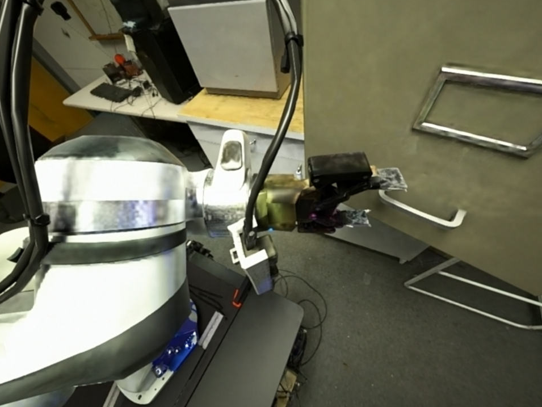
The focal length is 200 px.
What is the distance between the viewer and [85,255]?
0.395 ft

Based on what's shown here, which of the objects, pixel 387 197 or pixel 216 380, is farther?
pixel 216 380

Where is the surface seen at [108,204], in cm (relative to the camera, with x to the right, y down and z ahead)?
(-10.2, 0.0, 12.6)

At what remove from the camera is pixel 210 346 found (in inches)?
20.48

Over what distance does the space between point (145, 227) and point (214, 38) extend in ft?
2.769

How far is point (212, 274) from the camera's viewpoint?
2.095 ft

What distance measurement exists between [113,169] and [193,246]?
593 millimetres

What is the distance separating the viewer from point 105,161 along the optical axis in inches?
4.97

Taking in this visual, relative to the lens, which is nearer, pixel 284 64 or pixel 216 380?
pixel 284 64

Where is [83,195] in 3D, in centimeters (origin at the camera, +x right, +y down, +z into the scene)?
(-11.3, -0.5, 12.2)

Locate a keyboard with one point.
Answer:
[119,96]

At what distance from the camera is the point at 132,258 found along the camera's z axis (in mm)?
132

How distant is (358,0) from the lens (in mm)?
154

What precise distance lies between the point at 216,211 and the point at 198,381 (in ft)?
1.691

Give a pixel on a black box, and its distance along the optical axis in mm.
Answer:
(141, 13), 951 mm

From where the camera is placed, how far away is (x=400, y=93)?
18.2cm

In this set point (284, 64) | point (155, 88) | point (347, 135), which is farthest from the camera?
point (155, 88)

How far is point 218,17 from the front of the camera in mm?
652

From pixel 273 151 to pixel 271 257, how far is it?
107mm
